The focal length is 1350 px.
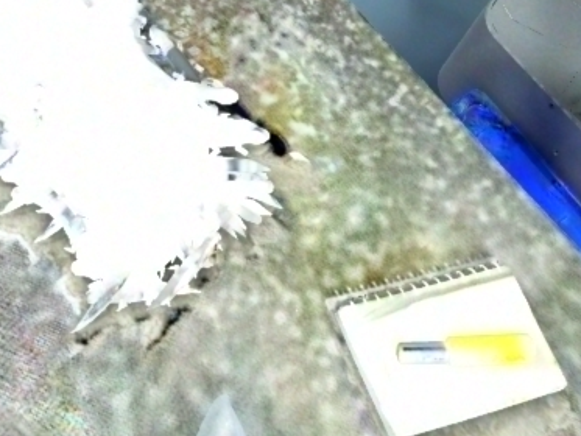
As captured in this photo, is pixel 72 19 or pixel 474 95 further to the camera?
pixel 474 95

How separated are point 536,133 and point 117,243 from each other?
972mm

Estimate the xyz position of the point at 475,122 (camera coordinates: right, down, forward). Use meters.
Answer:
(0.259, -0.135, 1.912)

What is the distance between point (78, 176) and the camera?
1.020 metres

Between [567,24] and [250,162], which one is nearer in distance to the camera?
[250,162]

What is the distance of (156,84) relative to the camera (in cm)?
107.1

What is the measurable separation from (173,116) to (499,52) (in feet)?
2.792

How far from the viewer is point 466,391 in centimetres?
104.1

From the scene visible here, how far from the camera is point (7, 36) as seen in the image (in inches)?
41.32

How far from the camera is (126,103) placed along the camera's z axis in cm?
104.2

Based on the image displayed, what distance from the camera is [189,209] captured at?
3.418 ft

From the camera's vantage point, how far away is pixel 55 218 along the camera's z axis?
101.4cm

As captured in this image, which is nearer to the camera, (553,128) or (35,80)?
(35,80)

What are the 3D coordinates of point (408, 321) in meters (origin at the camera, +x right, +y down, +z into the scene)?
(0.090, 0.079, 1.051)

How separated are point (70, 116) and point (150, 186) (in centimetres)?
8.1

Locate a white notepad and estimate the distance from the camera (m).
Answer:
(497, 293), 1.080 m

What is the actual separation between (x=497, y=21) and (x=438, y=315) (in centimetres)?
85.1

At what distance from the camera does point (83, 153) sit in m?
1.025
